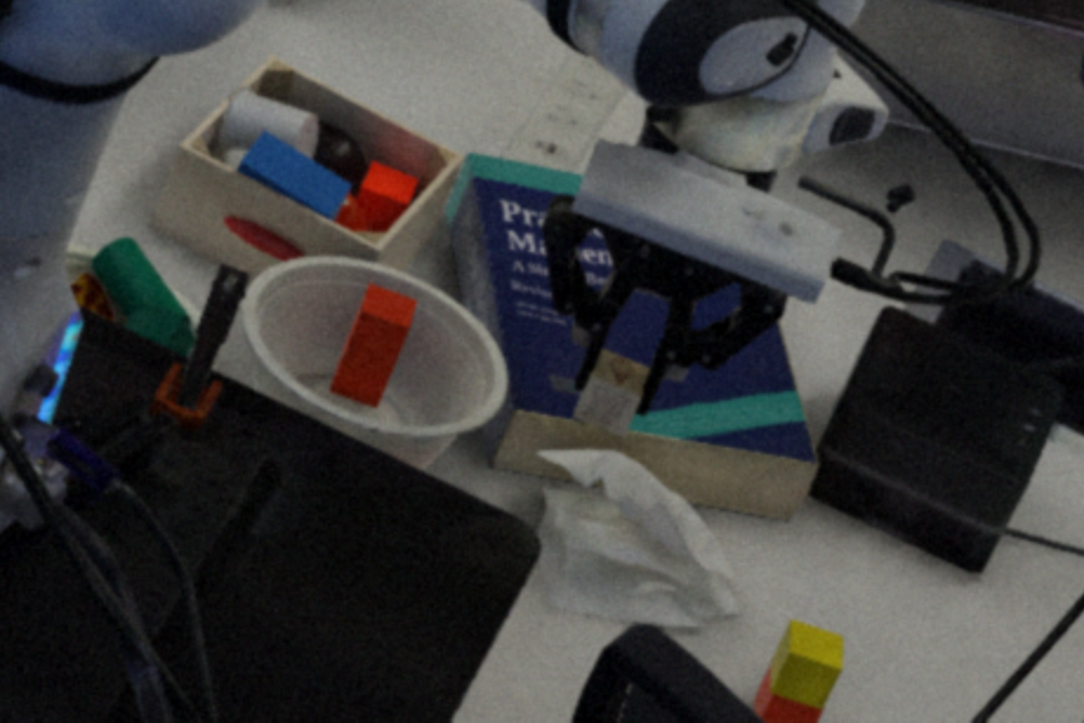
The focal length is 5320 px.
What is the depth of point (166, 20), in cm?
229.3
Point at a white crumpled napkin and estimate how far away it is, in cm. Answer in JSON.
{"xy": [656, 531], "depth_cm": 291.2}
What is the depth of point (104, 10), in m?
2.293
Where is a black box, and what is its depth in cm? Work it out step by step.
Pixel: (964, 450)
Edge pixels: (839, 395), (1029, 484)
Size in pixels = sqrt((1029 - 839)^2 + (484 - 395)^2) = 210 px
Actual size ≈ 11.9 cm
Distance from the camera = focal length * actual size / size in pixels = 5320 * 11.9 / 210 = 301.5 cm
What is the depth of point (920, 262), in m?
3.309
